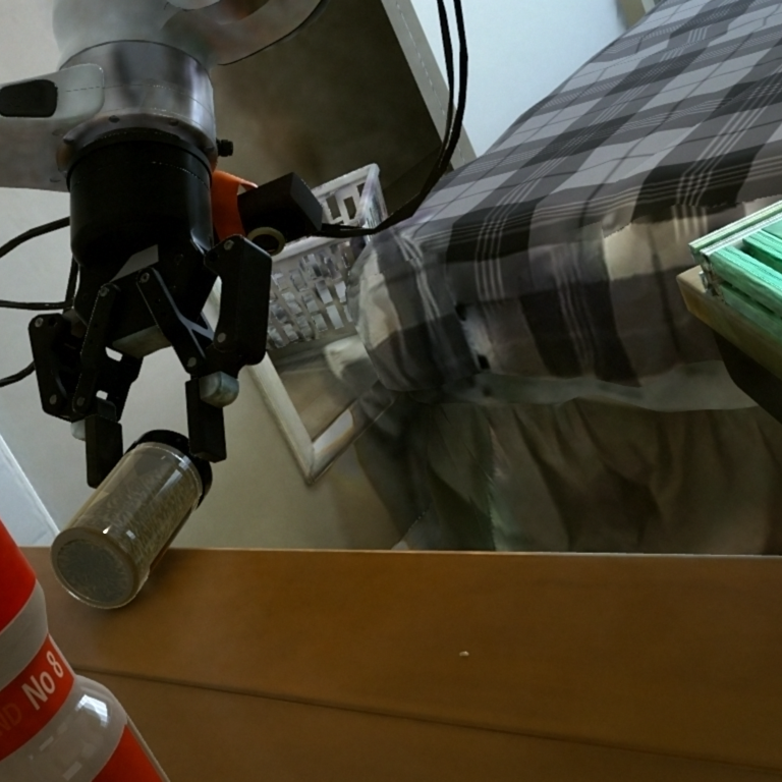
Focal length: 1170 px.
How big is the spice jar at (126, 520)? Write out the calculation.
Physical span ≈ 8.6 cm
Endpoints: (74, 596), (176, 449)
Span in pixels = √((176 − 74)² + (596 − 449)²) = 179 px
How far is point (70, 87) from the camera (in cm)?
60.4
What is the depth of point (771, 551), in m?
1.77
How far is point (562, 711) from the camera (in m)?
0.33
